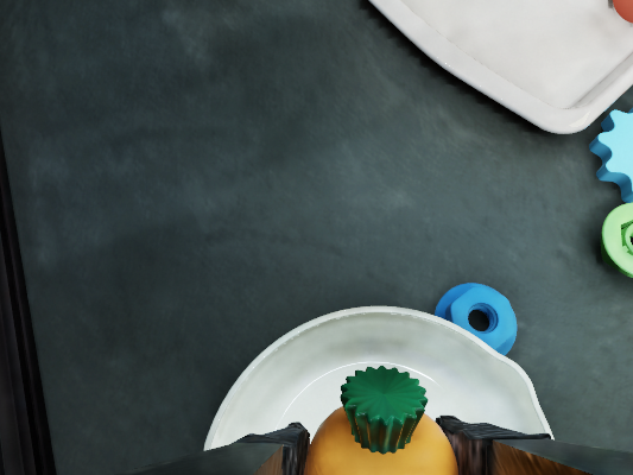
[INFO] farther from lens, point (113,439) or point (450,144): point (450,144)
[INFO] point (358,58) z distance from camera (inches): 9.8
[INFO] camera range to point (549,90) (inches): 9.2
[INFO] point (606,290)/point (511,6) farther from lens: point (511,6)
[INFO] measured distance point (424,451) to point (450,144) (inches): 6.6
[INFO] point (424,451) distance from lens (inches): 3.7
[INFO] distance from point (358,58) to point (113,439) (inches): 8.4
